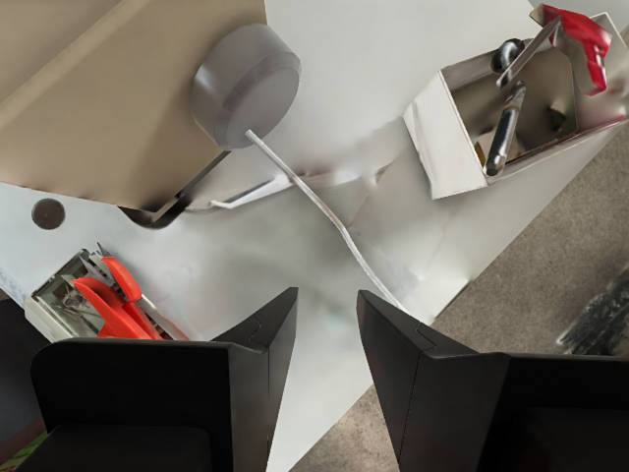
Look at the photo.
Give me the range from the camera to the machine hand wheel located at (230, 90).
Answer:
Approximately 10.9 centimetres.
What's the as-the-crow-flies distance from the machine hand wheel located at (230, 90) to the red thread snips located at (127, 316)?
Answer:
Estimated: 17.5 centimetres.
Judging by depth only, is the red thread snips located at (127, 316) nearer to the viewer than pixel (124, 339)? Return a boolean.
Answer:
False
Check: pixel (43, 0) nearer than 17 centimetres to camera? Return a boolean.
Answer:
True
